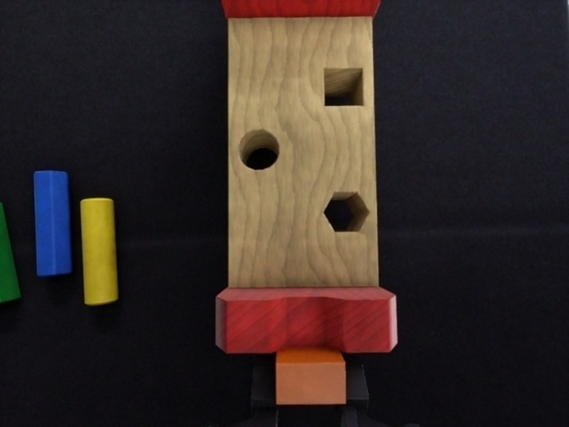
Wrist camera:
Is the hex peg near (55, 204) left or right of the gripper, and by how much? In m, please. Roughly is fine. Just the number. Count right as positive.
-0.13
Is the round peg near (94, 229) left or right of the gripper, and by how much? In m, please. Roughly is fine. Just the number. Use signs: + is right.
-0.10
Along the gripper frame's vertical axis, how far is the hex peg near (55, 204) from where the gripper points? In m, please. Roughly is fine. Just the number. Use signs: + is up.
0.03
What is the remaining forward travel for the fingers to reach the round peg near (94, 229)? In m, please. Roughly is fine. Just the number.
0.07
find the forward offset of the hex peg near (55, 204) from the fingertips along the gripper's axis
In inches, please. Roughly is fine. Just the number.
3
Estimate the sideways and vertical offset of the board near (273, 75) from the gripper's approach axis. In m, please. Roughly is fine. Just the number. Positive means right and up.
[-0.01, 0.09]
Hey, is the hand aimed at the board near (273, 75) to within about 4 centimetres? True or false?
false
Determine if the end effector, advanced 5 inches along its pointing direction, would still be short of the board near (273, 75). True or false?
false
